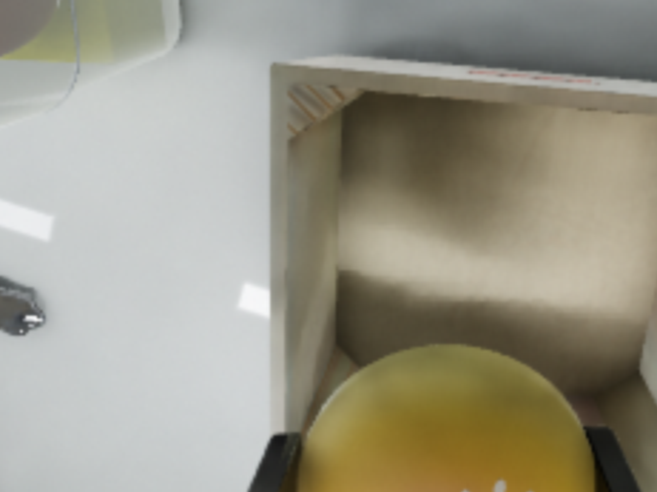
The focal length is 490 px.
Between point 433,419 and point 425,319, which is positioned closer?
point 433,419

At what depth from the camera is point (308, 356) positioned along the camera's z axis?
17.3 cm

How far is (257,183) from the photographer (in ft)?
0.66

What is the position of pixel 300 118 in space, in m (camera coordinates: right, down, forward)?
(-0.005, -0.032, 0.119)

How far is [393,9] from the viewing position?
160 mm

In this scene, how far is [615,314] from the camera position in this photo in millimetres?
178

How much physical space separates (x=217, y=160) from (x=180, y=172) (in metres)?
0.02

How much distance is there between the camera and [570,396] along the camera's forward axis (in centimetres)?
19.6

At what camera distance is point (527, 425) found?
10.3 cm

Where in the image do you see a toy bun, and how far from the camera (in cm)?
[422, 433], 10.7 cm

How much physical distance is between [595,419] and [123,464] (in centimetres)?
21.2

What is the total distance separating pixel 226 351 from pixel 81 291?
0.213ft

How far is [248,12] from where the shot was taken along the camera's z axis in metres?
0.17

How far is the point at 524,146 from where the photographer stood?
0.16 m

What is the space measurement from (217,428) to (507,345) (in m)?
0.14

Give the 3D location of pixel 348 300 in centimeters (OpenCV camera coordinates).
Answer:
(1.1, 1.8, 20.4)
